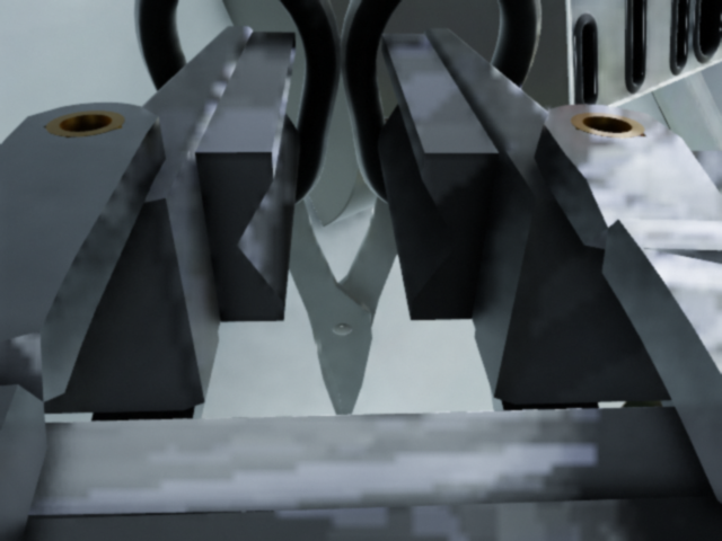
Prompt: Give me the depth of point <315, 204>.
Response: 332 millimeters

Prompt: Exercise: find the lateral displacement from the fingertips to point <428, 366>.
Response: 54 millimeters right

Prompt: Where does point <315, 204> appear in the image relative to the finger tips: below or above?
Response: below

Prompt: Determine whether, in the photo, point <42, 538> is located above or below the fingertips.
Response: below

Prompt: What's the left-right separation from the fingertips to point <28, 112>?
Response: 144 millimeters left

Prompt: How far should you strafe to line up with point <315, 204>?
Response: 13 millimeters left

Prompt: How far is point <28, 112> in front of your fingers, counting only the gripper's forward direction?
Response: 168 millimeters

